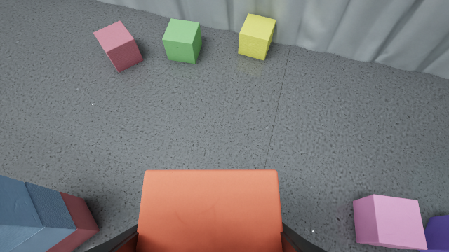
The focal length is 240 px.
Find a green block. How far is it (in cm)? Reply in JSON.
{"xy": [177, 32], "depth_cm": 42.2}
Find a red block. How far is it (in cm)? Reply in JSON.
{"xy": [122, 43], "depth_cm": 40.7}
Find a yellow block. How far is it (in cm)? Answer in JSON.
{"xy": [254, 42], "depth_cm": 42.8}
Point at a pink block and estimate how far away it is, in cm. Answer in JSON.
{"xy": [393, 220], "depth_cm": 28.3}
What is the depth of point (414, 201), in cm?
29.3
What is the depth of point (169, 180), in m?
0.10
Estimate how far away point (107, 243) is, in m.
0.08
